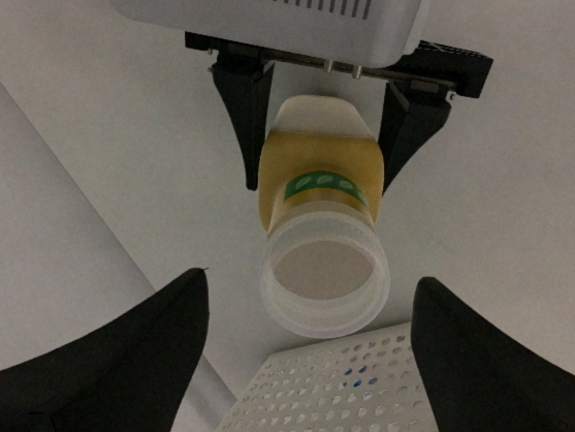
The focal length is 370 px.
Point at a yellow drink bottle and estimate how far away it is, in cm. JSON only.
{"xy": [322, 134], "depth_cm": 16.9}
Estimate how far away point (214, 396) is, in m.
0.499
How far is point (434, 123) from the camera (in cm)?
17.6
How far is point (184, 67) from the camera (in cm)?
32.6
